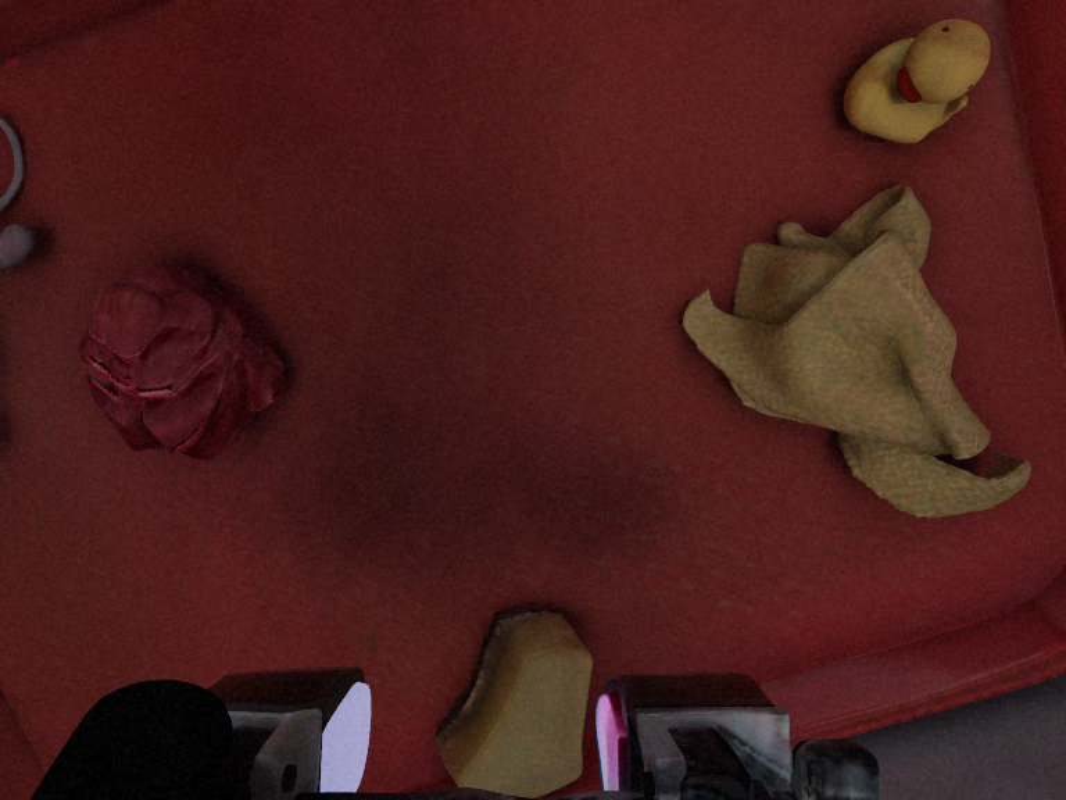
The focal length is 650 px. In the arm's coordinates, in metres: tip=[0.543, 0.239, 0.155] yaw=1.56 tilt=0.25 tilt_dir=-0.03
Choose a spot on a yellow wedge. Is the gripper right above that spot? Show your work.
Yellow wedge: at (505, 750)
Going straight down, the gripper lands at: (504, 555)
Error right in the image ~ 0.002 m
Error up in the image ~ -0.053 m
Image right, in the arm's axes = (cos(yaw), sin(yaw)) = (cos(1.56), sin(1.56)) = (0.011, 1.000)
Image up, in the arm's axes = (-sin(yaw), cos(yaw)) = (-1.000, 0.011)
Move = error right * image right + error up * image up = 0.002 * (0.011, 1.000) + (-0.053) * (-1.000, 0.011) = (0.053, 0.001) m
Goal = tip + move = (0.543, 0.239) + (0.053, 0.001) = (0.596, 0.240) m
Distance to move = sqrt(0.053**2 + 0.001**2) = 0.053 m
Lined up (within 0.02 m)? 0.053 >= 0.02, so no
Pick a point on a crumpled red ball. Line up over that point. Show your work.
Crumpled red ball: at (201, 342)
Going straight down, the gripper lands at: (504, 555)
Error right in the image ~ -0.081 m
Error up in the image ~ 0.076 m
Image right, in the arm's axes = (cos(yaw), sin(yaw)) = (cos(1.56), sin(1.56)) = (0.011, 1.000)
Image up, in the arm's axes = (-sin(yaw), cos(yaw)) = (-1.000, 0.011)
Move = error right * image right + error up * image up = -0.081 * (0.011, 1.000) + 0.076 * (-1.000, 0.011) = (-0.077, -0.080) m
Goal = tip + move = (0.543, 0.239) + (-0.077, -0.080) = (0.466, 0.159) m
Distance to move = sqrt((-0.077)**2 + (-0.080)**2) = 0.111 m
Already lined up (within 0.02 m)? 0.111 >= 0.02, so no
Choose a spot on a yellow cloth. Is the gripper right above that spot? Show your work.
Yellow cloth: at (845, 297)
Going straight down, the gripper lands at: (504, 555)
Error right in the image ~ 0.091 m
Error up in the image ~ 0.088 m
Image right, in the arm's axes = (cos(yaw), sin(yaw)) = (cos(1.56), sin(1.56)) = (0.011, 1.000)
Image up, in the arm's axes = (-sin(yaw), cos(yaw)) = (-1.000, 0.011)
Move = error right * image right + error up * image up = 0.091 * (0.011, 1.000) + 0.088 * (-1.000, 0.011) = (-0.087, 0.092) m
Goal = tip + move = (0.543, 0.239) + (-0.087, 0.092) = (0.456, 0.331) m
Distance to move = sqrt((-0.087)**2 + 0.092**2) = 0.127 m
Lined up (within 0.02 m)? 0.127 >= 0.02, so no
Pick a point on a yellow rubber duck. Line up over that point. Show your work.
Yellow rubber duck: at (895, 110)
Going straight down, the gripper lands at: (504, 555)
Error right in the image ~ 0.109 m
Error up in the image ~ 0.138 m
Image right, in the arm's axes = (cos(yaw), sin(yaw)) = (cos(1.56), sin(1.56)) = (0.011, 1.000)
Image up, in the arm's axes = (-sin(yaw), cos(yaw)) = (-1.000, 0.011)
Move = error right * image right + error up * image up = 0.109 * (0.011, 1.000) + 0.138 * (-1.000, 0.011) = (-0.137, 0.111) m
Goal = tip + move = (0.543, 0.239) + (-0.137, 0.111) = (0.406, 0.350) m
Distance to move = sqrt((-0.137)**2 + 0.111**2) = 0.176 m
Already lined up (within 0.02 m)? 0.176 >= 0.02, so no
